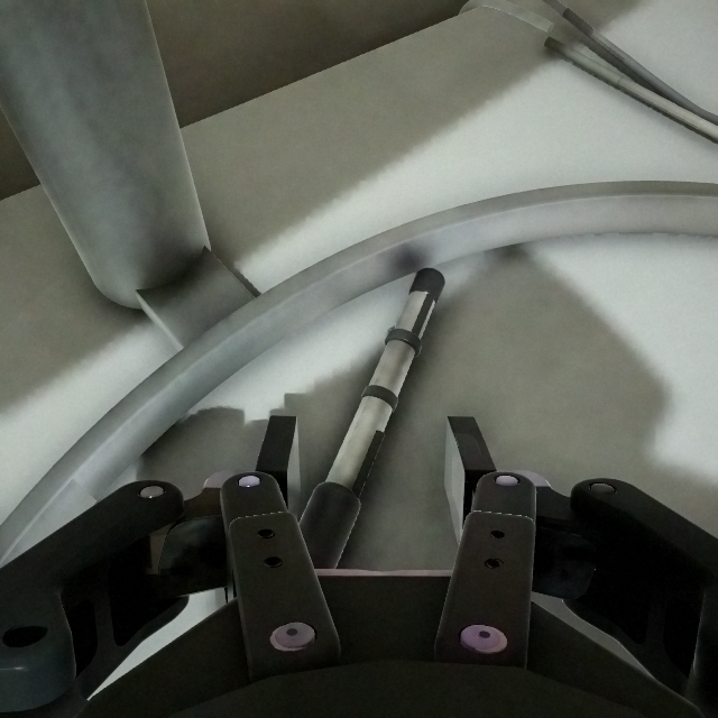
Operator: How much distance separates the camera from the cable at x=574, y=18? (Unit: centimeters)
Robot: 29.9 cm
Operator: How far from the camera would you say the surface at x=202, y=595 is? (Unit: centimeters)
Robot: 19.3 cm
Operator: Tell me the distance between the camera and the surface at x=153, y=209. (Unit: centimeters)
Robot: 19.8 cm
Operator: is the surface at x=497, y=583 nearer to camera compared to the surface at x=434, y=58
Write 1 for yes and 0 for no.
Robot: 1
Operator: Give the depth of the surface at x=410, y=536 relative to the camera. (Unit: centimeters)
Robot: 20.1 cm
Operator: Please determine how far apart the surface at x=434, y=58 and the cable at x=574, y=18 are. (Unit: centimeters)
Robot: 6.1 cm
Operator: Say how far the surface at x=355, y=389 is from the surface at x=202, y=595. (Unit: centimeters)
Robot: 7.5 cm
